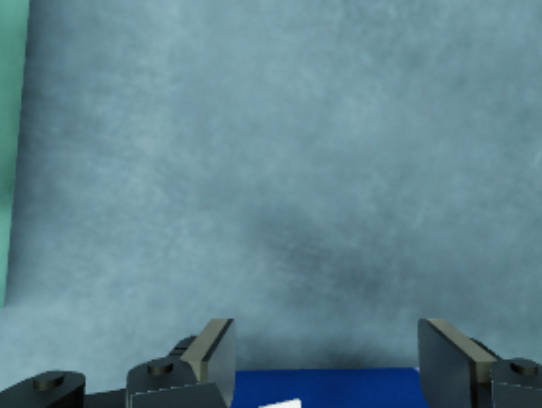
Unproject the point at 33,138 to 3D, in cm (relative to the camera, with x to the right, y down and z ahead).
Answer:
(-9.4, -3.0, 17.1)

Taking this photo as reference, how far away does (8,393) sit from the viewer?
8.1cm

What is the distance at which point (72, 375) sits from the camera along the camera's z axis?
3.45 inches

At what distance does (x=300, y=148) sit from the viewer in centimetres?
16.3

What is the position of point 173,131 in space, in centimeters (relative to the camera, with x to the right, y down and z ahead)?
(-3.8, -3.2, 16.5)

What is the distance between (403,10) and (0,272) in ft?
0.63

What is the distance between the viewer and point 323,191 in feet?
0.55

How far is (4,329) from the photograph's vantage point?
0.628ft

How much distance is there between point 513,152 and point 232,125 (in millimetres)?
113

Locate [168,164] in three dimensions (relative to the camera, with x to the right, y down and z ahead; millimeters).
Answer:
(-40, -19, 169)

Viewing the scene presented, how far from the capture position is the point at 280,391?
0.17 m

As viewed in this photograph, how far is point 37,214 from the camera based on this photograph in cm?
17.8

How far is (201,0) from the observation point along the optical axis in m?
0.15

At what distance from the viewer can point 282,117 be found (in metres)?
0.16
